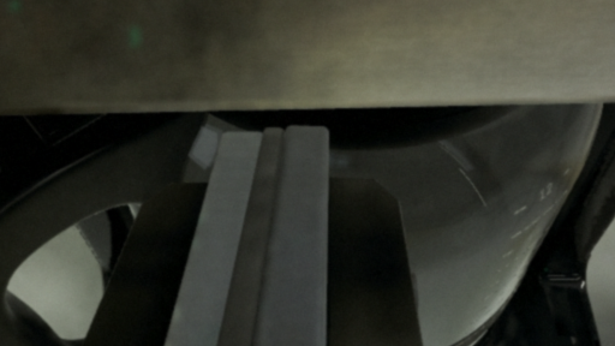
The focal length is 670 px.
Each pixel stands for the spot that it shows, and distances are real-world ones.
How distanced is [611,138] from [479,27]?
0.459 ft

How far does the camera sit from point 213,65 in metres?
0.093

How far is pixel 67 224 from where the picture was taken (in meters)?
0.141

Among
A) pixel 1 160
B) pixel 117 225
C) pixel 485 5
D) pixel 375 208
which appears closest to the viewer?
pixel 375 208

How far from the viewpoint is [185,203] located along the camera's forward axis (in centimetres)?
6.4

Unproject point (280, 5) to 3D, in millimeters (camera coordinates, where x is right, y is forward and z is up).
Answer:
(-3, 84, 21)

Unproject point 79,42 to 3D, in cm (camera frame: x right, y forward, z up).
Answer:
(-3.0, 9.0, 1.7)

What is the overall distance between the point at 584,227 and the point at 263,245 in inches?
8.94

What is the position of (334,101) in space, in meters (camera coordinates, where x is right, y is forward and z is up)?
(0.004, 0.100, 0.011)

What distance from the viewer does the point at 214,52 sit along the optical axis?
0.299 feet

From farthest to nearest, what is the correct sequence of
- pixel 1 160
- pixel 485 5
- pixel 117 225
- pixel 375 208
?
pixel 117 225, pixel 1 160, pixel 485 5, pixel 375 208

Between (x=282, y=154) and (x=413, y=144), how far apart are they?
0.262 ft

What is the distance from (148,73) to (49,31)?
0.014m

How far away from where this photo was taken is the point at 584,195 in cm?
23.2

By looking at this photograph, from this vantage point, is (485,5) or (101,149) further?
(101,149)

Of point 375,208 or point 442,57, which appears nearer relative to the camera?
point 375,208

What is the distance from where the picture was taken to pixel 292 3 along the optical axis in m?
0.084

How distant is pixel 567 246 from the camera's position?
0.863ft

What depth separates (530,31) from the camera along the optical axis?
8.8 centimetres

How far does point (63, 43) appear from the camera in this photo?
0.295 ft

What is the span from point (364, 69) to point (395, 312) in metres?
0.051

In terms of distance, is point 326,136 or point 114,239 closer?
point 326,136

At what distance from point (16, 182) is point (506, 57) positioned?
9.3 cm
